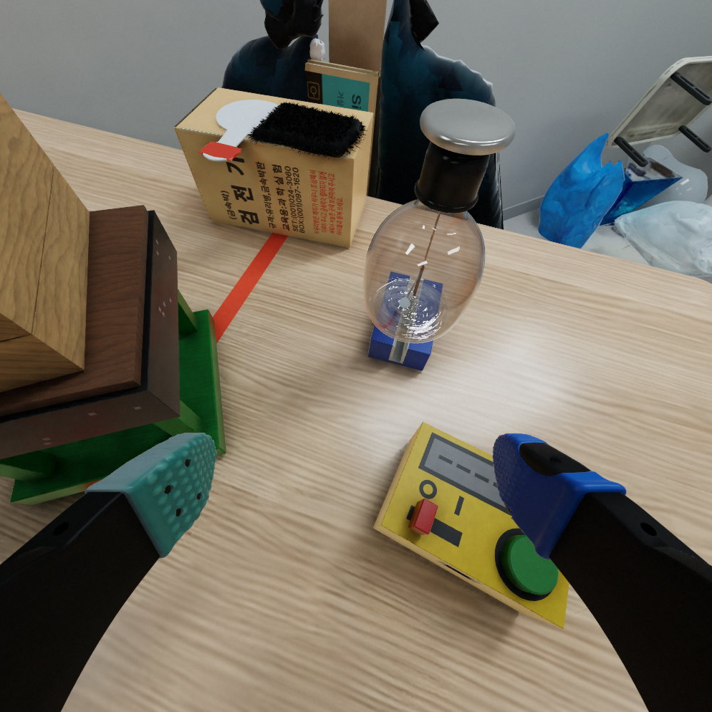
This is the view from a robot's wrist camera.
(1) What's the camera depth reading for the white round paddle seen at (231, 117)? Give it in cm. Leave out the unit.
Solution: 30.0
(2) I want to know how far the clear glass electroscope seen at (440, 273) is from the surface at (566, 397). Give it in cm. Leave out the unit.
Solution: 18.1
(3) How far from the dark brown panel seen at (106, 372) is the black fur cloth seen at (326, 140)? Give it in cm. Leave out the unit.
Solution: 24.9
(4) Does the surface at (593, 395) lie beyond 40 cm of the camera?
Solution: No.
